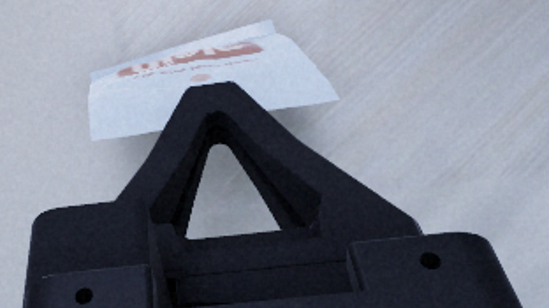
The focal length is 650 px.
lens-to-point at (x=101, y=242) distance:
0.096 m
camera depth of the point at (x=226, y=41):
0.225 m
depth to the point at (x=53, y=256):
0.094 m
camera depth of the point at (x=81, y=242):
0.096 m
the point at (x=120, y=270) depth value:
0.089 m
